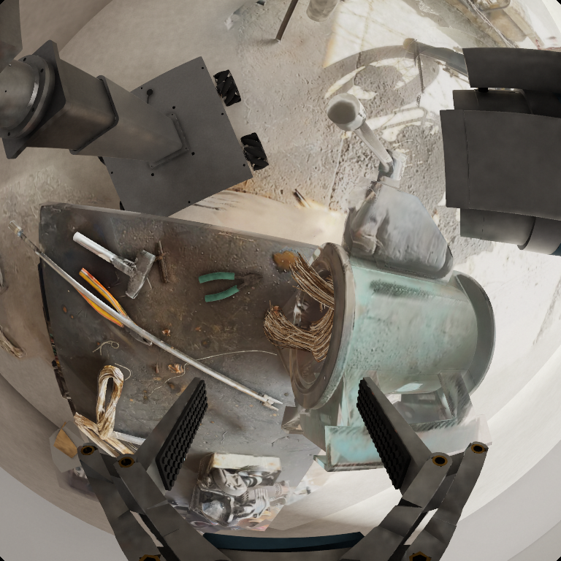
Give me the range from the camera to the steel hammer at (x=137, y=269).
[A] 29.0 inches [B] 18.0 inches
B
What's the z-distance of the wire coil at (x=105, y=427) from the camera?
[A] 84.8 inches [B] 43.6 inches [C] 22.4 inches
C
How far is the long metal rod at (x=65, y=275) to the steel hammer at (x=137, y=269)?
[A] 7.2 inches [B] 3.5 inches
A
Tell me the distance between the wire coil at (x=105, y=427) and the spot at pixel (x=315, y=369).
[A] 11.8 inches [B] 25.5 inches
B
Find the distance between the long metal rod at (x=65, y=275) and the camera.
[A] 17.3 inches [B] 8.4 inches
A
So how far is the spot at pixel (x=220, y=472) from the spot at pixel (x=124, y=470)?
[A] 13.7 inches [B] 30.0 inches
B
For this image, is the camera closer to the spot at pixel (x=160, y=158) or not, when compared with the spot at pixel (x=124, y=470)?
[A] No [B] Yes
A
